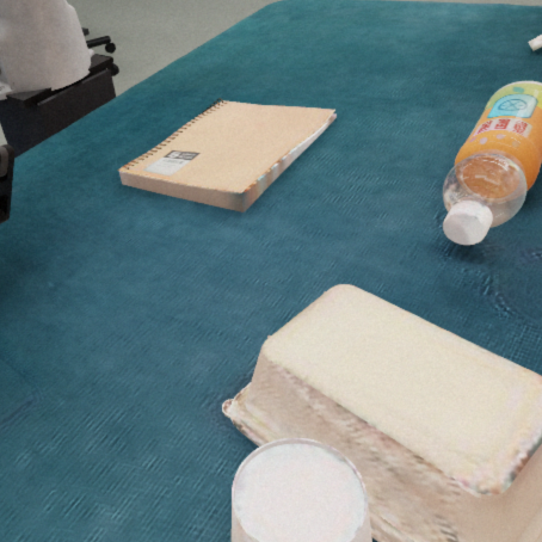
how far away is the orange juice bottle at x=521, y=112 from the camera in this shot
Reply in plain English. It's 54.6 centimeters away.
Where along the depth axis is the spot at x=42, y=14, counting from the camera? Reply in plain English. I'd estimate 79.0 centimeters.
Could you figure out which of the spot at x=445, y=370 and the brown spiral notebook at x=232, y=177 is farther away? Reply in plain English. The brown spiral notebook at x=232, y=177 is farther.
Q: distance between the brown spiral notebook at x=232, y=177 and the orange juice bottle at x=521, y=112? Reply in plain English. Roughly 24.7 centimeters in a straight line.
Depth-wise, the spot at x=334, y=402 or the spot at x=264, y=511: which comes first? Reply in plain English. The spot at x=264, y=511 sits closer.
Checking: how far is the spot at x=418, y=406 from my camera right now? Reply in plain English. Its depth is about 32.1 centimeters.
